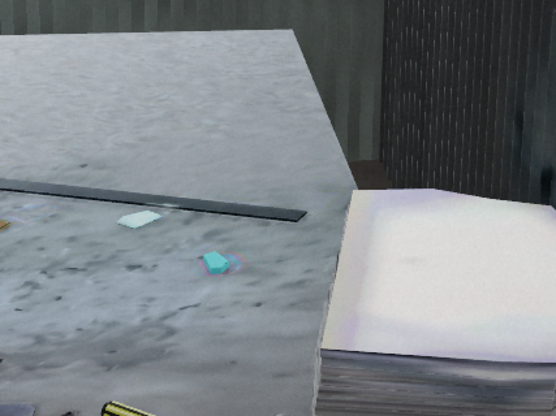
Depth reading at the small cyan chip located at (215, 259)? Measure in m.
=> 2.20 m
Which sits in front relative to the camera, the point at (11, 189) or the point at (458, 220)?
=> the point at (458, 220)
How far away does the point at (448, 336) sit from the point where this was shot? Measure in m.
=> 1.58 m
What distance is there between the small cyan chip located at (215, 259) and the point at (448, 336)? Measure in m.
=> 0.67 m
